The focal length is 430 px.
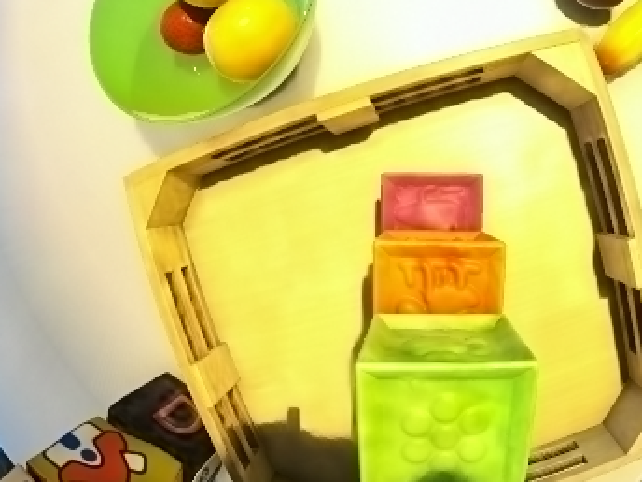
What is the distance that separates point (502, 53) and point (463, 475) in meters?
0.204

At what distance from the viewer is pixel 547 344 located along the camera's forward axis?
0.850ft

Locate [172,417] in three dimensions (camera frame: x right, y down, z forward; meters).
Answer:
(-0.112, 0.126, 0.287)

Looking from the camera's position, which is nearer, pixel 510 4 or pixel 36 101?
pixel 510 4

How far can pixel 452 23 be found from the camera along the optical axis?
257mm

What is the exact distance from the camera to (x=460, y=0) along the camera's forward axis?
25.3cm

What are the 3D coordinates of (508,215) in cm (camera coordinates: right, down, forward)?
(11.9, -1.6, 25.7)

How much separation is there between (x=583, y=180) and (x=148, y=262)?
0.287 m

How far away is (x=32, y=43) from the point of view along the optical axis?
1.130ft

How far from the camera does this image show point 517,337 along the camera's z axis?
0.131 meters

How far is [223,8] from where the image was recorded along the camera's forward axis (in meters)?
0.234

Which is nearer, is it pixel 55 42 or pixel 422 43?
pixel 422 43

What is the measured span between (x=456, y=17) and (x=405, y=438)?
0.259 meters

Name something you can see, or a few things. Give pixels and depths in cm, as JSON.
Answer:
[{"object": "yellow banana", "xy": [641, 21], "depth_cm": 19.4}, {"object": "green block", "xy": [460, 406], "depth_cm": 11.9}, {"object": "orange block", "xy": [452, 262], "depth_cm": 16.5}, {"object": "pink block", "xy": [417, 195], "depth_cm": 22.0}]

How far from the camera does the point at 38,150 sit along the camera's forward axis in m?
0.349

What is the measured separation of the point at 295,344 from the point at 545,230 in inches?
7.35

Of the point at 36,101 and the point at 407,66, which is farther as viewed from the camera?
the point at 36,101

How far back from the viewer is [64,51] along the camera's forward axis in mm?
334
